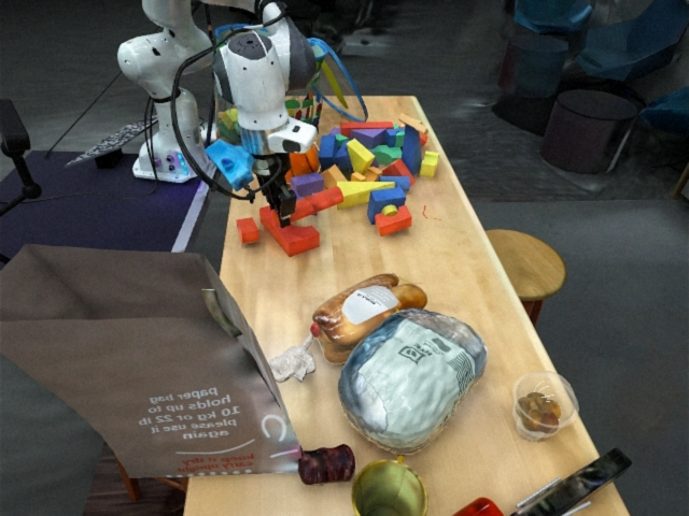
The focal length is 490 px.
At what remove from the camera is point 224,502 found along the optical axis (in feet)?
2.160

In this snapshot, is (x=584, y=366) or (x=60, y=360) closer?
(x=60, y=360)

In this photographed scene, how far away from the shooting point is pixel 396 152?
4.435 ft

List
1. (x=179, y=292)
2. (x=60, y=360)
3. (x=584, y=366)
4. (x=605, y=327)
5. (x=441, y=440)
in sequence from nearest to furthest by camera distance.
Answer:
1. (x=60, y=360)
2. (x=179, y=292)
3. (x=441, y=440)
4. (x=584, y=366)
5. (x=605, y=327)

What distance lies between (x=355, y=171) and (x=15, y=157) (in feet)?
2.399

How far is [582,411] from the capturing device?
6.381 feet

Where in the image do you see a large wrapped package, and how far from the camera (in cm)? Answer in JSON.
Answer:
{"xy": [387, 383], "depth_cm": 68.1}

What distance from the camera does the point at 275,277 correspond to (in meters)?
1.000

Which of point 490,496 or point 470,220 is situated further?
point 470,220

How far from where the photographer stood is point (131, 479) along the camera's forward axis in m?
1.558

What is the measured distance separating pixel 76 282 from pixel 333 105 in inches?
47.50

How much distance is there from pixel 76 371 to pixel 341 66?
108.4 cm

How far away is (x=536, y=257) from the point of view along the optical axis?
1.594 meters

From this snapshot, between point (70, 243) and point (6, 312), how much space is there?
833 mm

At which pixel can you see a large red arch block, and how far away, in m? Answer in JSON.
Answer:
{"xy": [297, 237], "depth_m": 1.045}

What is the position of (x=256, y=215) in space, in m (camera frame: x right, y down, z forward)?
(-0.207, -0.100, 1.164)

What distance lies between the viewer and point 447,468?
706 millimetres

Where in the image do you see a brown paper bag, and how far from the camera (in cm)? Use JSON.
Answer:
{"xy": [149, 323], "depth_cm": 47.7}

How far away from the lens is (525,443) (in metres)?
0.740

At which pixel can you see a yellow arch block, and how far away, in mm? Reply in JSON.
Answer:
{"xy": [426, 167], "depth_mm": 1311}

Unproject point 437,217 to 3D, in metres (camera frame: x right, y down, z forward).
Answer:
(0.224, -0.097, 1.185)

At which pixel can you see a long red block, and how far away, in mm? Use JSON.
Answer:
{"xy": [319, 199], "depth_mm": 1007}
